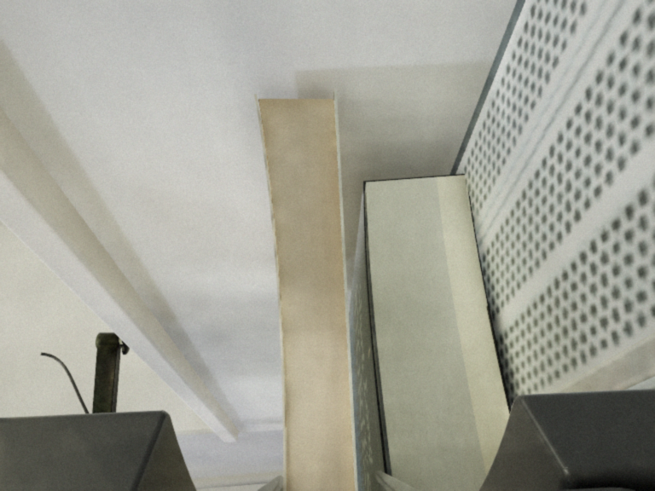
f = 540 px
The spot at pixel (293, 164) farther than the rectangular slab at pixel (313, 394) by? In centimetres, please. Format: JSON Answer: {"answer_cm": 3.4}
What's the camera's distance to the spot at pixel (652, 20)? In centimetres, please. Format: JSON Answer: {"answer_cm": 10.5}
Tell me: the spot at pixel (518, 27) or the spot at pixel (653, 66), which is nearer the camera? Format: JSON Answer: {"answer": "spot at pixel (653, 66)"}
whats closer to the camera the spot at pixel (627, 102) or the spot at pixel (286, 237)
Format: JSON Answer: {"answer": "spot at pixel (627, 102)"}
